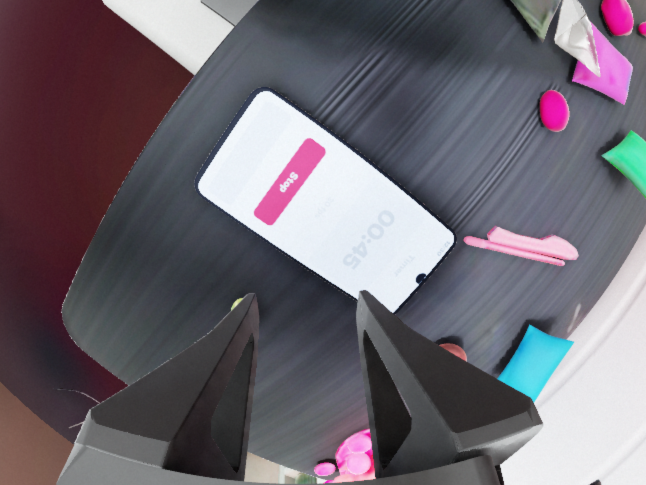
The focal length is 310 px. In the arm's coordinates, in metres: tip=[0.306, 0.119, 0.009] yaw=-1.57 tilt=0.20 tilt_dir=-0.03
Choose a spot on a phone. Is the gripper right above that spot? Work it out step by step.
Phone: at (283, 165)
Spot straight below the gripper: (304, 246)
Offset right in the image ≈ -0.010 m
Offset up in the image ≈ 0.045 m
Image right, in the arm's axes = (cos(yaw), sin(yaw)) = (cos(-1.57), sin(-1.57)) = (0.001, -1.000)
Image up, in the arm's axes = (-sin(yaw), cos(yaw)) = (1.000, 0.001)
Move = offset right * image right + offset up * image up = -0.010 * (0.001, -1.000) + 0.045 * (1.000, 0.001) = (0.045, 0.010) m
Goal = tip + move = (0.306, 0.119) + (0.045, 0.010) = (0.351, 0.129) m
Distance to move = sqrt(0.045^2 + 0.010^2) = 0.046 m
Lined up (within 0.02 m)? 0.046 >= 0.02, so no
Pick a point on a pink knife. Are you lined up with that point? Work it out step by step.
Pink knife: at (552, 244)
Spot straight below the gripper: (304, 246)
Offset right in the image ≈ 0.184 m
Offset up in the image ≈ -0.014 m
Image right, in the arm's axes = (cos(yaw), sin(yaw)) = (cos(-1.57), sin(-1.57)) = (0.001, -1.000)
Image up, in the arm's axes = (-sin(yaw), cos(yaw)) = (1.000, 0.001)
Move = offset right * image right + offset up * image up = 0.184 * (0.001, -1.000) + (-0.014) * (1.000, 0.001) = (-0.014, -0.184) m
Goal = tip + move = (0.306, 0.119) + (-0.014, -0.184) = (0.292, -0.065) m
Distance to move = sqrt((-0.014)^2 + (-0.184)^2) = 0.185 m
Lined up (within 0.02 m)? 0.185 >= 0.02, so no
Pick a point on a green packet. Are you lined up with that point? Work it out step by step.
Green packet: at (637, 160)
Spot straight below the gripper: (304, 246)
Offset right in the image ≈ 0.244 m
Offset up in the image ≈ 0.055 m
Image right, in the arm's axes = (cos(yaw), sin(yaw)) = (cos(-1.57), sin(-1.57)) = (0.001, -1.000)
Image up, in the arm's axes = (-sin(yaw), cos(yaw)) = (1.000, 0.001)
Move = offset right * image right + offset up * image up = 0.244 * (0.001, -1.000) + 0.055 * (1.000, 0.001) = (0.055, -0.244) m
Goal = tip + move = (0.306, 0.119) + (0.055, -0.244) = (0.361, -0.125) m
Distance to move = sqrt(0.055^2 + (-0.244)^2) = 0.250 m
Lined up (within 0.02 m)? 0.250 >= 0.02, so no
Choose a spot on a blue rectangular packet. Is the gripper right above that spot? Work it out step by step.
Blue rectangular packet: at (519, 374)
Spot straight below the gripper: (304, 246)
Offset right in the image ≈ 0.168 m
Offset up in the image ≈ -0.114 m
Image right, in the arm's axes = (cos(yaw), sin(yaw)) = (cos(-1.57), sin(-1.57)) = (0.001, -1.000)
Image up, in the arm's axes = (-sin(yaw), cos(yaw)) = (1.000, 0.001)
Move = offset right * image right + offset up * image up = 0.168 * (0.001, -1.000) + (-0.114) * (1.000, 0.001) = (-0.114, -0.168) m
Goal = tip + move = (0.306, 0.119) + (-0.114, -0.168) = (0.192, -0.049) m
Distance to move = sqrt((-0.114)^2 + (-0.168)^2) = 0.203 m
Lined up (within 0.02 m)? 0.203 >= 0.02, so no
